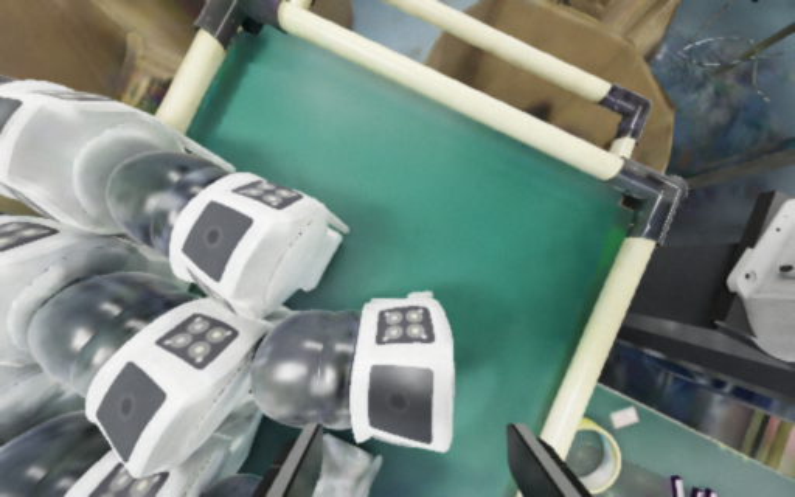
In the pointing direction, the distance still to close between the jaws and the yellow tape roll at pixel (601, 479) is 20.5 centimetres.
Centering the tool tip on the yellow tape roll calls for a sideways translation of 25.8 centimetres right.
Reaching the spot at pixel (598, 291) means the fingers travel 25.0 centimetres right, 4.5 centimetres up and 18.9 centimetres forward.
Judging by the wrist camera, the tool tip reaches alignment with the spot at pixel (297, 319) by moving up.
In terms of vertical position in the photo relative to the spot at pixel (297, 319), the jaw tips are further down.
